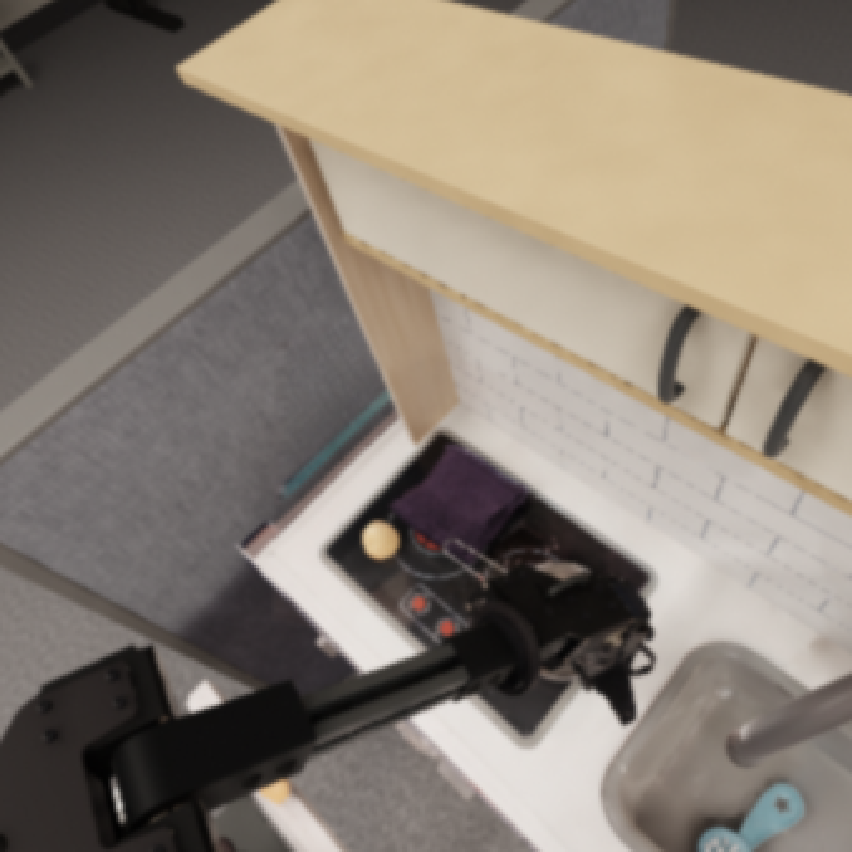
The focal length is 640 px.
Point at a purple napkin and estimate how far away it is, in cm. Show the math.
Location: (473, 503)
Opposite edges: (425, 540), (490, 465)
Apparent span = √((490 - 425)² + (540 - 465)²) = 99 px
Physical span ≈ 10.0 cm
Depth = focal length × physical span / apparent span = 640 × 10.0 / 99 = 64.6 cm
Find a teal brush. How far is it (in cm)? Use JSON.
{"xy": [727, 850], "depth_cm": 51.3}
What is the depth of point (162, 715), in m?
0.24
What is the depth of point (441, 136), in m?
0.28
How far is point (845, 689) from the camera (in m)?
0.35
